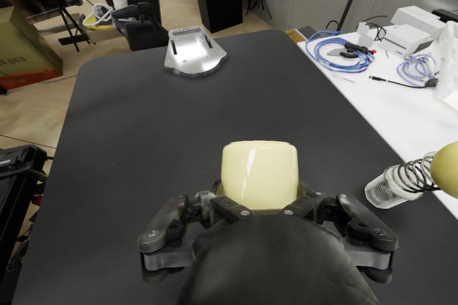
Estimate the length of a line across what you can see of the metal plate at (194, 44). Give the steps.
Real size ≈ 18.6 cm
Edge pixels: (166, 52), (225, 52)
Size in the image = 225 - 166 = 59 px
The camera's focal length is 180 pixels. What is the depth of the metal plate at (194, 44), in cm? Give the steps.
Distance = focal length * real size / size in the image = 180 * 18.6 / 59 = 56.7 cm
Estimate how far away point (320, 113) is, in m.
0.447
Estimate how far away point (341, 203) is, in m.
0.136
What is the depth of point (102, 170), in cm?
36.0
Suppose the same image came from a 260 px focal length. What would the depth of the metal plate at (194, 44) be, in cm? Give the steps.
Distance = focal length * real size / size in the image = 260 * 18.6 / 59 = 82.0 cm
